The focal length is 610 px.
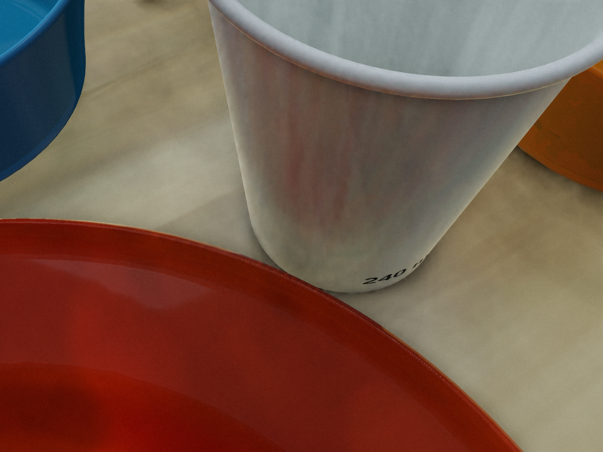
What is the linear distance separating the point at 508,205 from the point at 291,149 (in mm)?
97

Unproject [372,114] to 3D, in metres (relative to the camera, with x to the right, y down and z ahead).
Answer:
(0.011, -0.017, 0.092)

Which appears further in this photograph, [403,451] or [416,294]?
[416,294]

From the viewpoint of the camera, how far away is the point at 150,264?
0.140 meters

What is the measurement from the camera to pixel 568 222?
0.180 m

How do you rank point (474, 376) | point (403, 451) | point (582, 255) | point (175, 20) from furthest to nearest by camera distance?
point (175, 20) > point (582, 255) > point (474, 376) > point (403, 451)

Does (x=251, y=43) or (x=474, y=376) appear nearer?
(x=251, y=43)

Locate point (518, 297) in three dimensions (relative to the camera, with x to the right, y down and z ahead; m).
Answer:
(0.059, 0.019, 0.166)

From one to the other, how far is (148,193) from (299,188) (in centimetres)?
7.0

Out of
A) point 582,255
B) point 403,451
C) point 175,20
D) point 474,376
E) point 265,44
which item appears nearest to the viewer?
point 265,44

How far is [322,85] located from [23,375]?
0.094m

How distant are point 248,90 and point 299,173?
1.9 cm

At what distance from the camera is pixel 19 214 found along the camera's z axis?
168 mm

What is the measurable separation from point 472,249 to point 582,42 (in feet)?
0.245

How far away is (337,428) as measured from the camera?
0.128m

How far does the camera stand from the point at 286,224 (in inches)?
5.43

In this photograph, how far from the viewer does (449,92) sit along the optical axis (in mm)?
81

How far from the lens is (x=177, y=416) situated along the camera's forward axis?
0.132 m

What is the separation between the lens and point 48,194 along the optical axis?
0.564ft

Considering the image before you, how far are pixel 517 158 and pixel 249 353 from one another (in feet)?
0.360

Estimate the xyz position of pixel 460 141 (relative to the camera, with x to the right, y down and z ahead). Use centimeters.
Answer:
(2.6, -1.4, 9.8)

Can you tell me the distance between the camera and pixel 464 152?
10.2 centimetres

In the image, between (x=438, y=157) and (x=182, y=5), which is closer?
(x=438, y=157)
